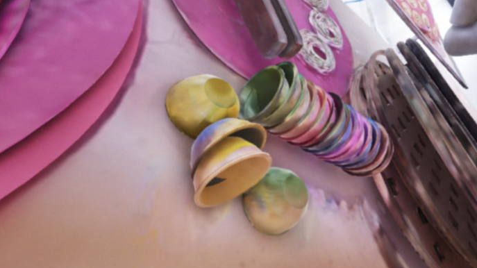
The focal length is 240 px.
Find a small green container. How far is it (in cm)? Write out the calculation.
Pixel: (282, 202)
Edge pixels: (252, 224), (301, 179)
Size in pixels = sqrt((301 - 252)**2 + (224 - 179)**2) = 67 px
True size ~ 5.3 cm
Depth = focal length * true size / size in pixels = 240 * 5.3 / 67 = 19.0 cm
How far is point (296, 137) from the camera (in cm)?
21.1
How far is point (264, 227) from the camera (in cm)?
18.4
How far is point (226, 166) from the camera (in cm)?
13.5
